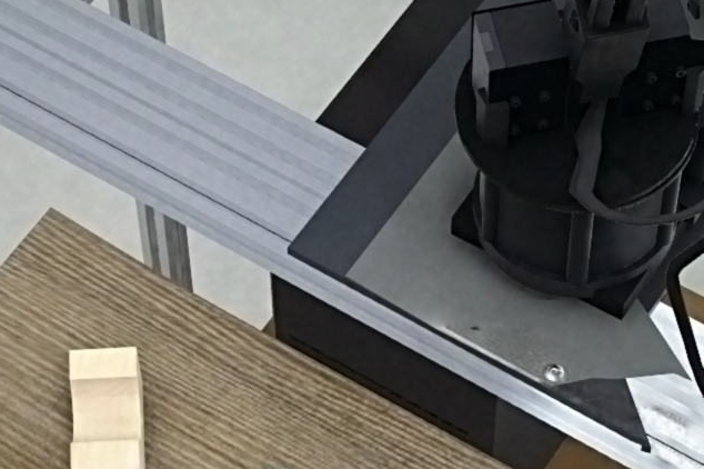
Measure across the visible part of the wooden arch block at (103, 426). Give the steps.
True size ≈ 3.0 cm
Edges: (73, 427), (144, 425)
Apparent size = √((144 − 73)² + (427 − 425)²) = 71 px
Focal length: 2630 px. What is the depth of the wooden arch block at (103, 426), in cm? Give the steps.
Depth = focal length × true size / apparent size = 2630 × 3.0 / 71 = 111.1 cm
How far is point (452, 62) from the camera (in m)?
1.213
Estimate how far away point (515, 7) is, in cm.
105.3
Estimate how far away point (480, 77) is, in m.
1.065
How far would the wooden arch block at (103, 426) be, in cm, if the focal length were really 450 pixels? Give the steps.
Depth = focal length × true size / apparent size = 450 × 3.0 / 71 = 19.0 cm
